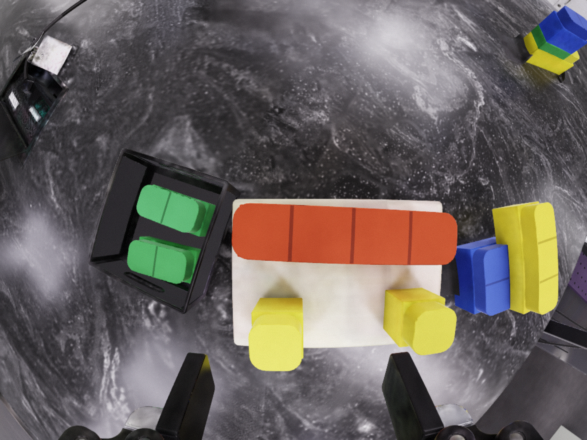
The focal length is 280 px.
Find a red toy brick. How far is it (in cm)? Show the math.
Pixel: (346, 238)
Edge pixels: (343, 264), (345, 206)
Size in the image = sqrt((345 - 343)**2 + (264 - 206)**2) = 58 px
Physical size ~ 2.9 cm
Distance from the camera = focal length * physical size / size in the image = 280 * 2.9 / 58 = 14.0 cm
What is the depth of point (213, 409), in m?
0.25
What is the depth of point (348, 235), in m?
0.14
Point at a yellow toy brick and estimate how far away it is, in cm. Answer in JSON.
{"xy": [533, 268], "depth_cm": 16.4}
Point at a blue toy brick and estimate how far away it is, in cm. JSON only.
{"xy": [480, 269], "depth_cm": 20.2}
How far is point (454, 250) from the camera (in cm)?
13.9
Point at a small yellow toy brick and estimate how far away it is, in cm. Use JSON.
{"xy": [265, 346], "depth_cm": 13.9}
